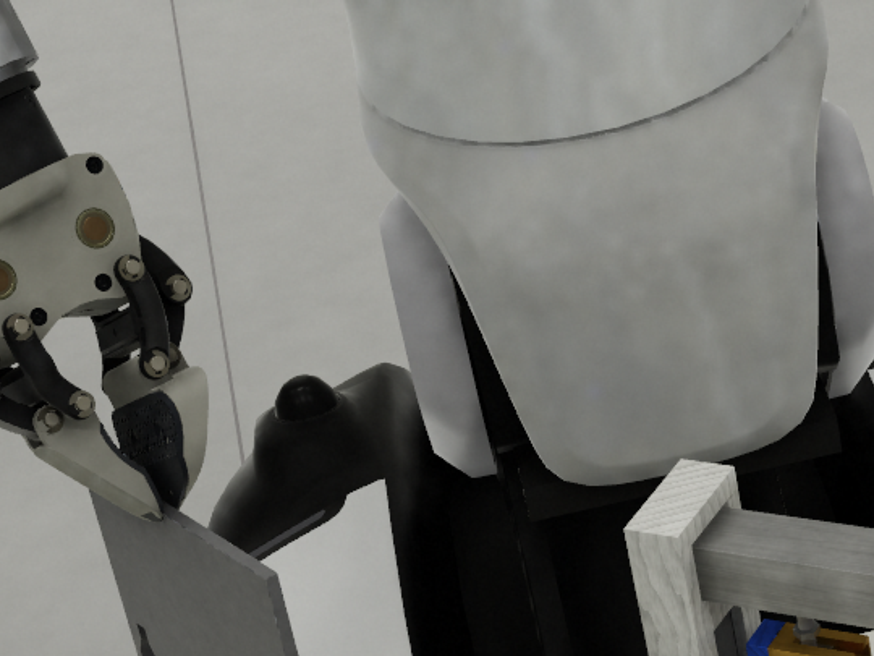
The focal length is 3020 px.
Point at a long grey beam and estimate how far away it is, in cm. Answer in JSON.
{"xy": [724, 559], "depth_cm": 98.0}
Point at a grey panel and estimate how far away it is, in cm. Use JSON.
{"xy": [233, 614], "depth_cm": 101.5}
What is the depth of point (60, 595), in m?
2.592
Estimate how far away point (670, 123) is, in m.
1.377
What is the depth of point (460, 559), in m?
2.077
